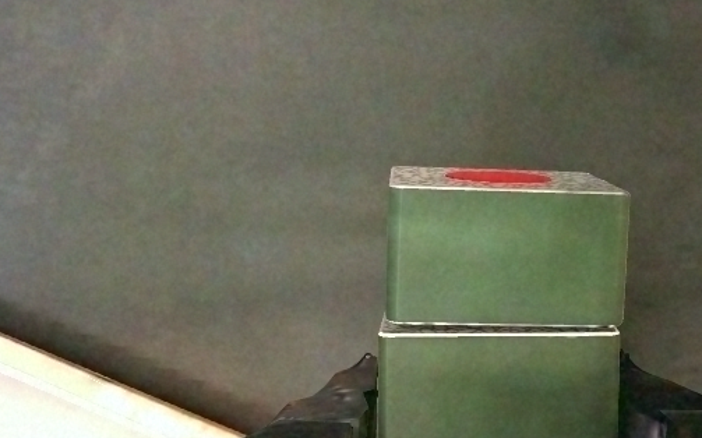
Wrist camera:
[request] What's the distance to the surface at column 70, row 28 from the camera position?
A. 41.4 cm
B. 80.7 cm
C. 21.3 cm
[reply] C
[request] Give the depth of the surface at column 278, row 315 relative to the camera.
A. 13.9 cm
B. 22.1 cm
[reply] B
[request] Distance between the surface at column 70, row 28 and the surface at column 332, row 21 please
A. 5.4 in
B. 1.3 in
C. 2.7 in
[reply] C
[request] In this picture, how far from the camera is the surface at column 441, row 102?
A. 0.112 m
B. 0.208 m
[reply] B
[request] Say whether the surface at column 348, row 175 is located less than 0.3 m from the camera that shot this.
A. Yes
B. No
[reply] A
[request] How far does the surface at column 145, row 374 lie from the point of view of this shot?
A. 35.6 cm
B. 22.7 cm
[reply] B
